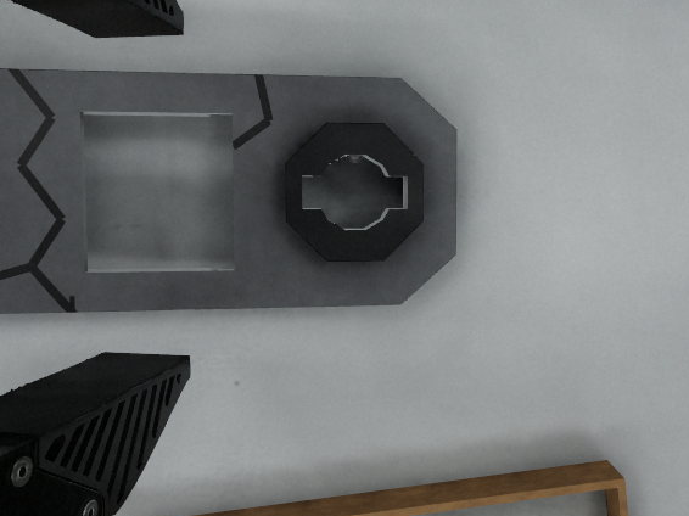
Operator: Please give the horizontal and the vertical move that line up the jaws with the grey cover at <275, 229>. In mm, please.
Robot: 29 to the right; 10 down
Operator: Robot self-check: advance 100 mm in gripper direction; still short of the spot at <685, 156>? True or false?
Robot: false
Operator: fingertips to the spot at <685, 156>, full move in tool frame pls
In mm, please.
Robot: 166 to the right; 15 up; 68 forward
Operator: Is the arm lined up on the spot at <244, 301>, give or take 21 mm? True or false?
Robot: false
